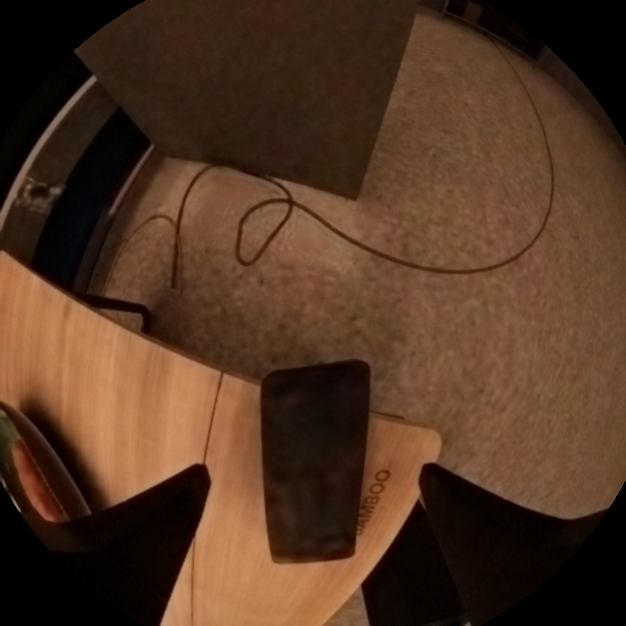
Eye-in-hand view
> Quick one: depth of the dark oblong block located at (325, 451) (cm)? Number only.
9.9
> Which has the larger depth value, point (342, 384) or point (350, 82)?
point (350, 82)
> How far does point (399, 485) lie from the point of view of this shot (cm)? Number only.
12.1
